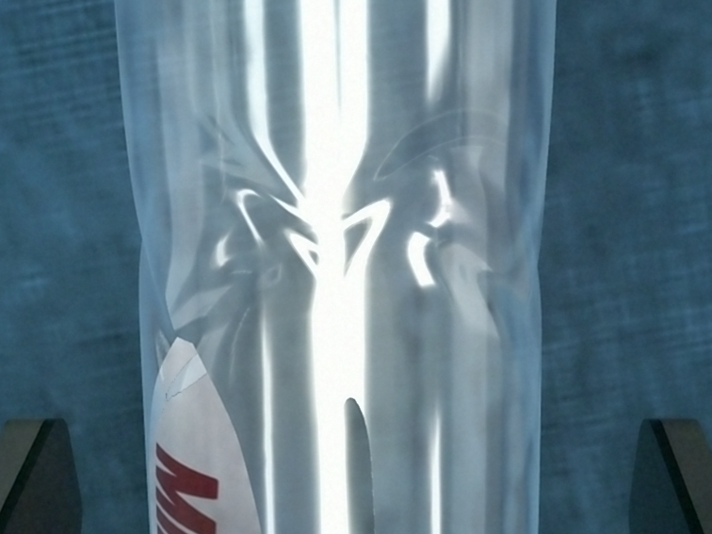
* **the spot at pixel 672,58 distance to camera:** 177 millimeters
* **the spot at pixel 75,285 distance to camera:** 192 millimeters
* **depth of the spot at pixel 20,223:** 189 millimeters
